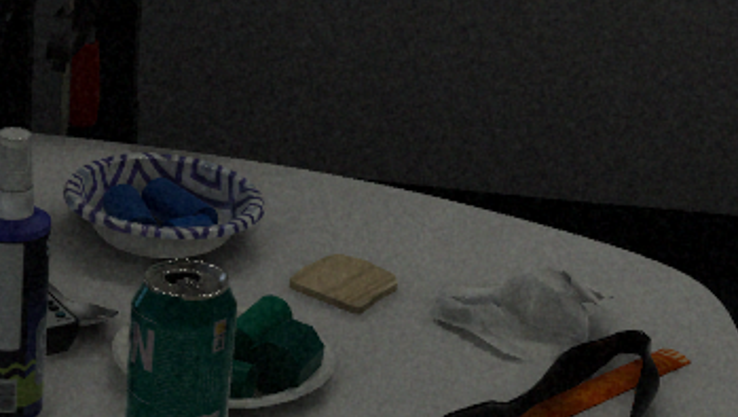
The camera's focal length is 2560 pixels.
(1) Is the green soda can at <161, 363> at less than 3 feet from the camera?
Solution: nope
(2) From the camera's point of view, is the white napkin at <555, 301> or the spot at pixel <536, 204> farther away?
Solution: spot at pixel <536, 204>
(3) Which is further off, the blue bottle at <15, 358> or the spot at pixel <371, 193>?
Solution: spot at pixel <371, 193>
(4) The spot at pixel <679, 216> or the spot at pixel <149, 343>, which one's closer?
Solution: spot at pixel <149, 343>
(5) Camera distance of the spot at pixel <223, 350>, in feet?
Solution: 5.3
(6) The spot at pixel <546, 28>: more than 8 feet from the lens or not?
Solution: yep
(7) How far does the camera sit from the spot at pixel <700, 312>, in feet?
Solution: 6.3
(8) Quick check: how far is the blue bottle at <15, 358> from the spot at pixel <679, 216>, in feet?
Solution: 7.3
